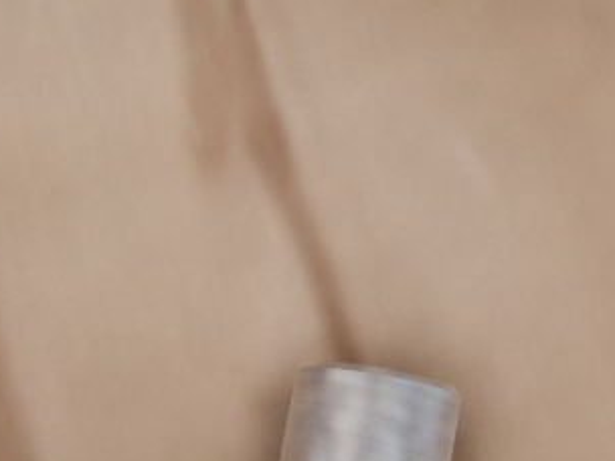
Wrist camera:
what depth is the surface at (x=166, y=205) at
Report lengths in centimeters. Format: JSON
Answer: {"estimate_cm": 17.2}
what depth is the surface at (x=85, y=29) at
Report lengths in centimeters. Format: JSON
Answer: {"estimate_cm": 17.7}
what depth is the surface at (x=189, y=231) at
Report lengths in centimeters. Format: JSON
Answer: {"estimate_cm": 17.1}
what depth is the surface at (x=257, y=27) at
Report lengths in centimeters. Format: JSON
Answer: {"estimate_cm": 17.5}
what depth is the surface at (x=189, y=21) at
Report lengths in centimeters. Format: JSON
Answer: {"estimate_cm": 17.6}
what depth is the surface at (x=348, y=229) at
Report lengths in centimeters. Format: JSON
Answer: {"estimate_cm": 16.9}
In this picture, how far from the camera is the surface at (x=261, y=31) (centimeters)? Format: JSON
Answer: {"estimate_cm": 17.4}
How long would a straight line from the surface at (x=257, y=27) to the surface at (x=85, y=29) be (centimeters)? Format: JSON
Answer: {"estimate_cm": 2.5}
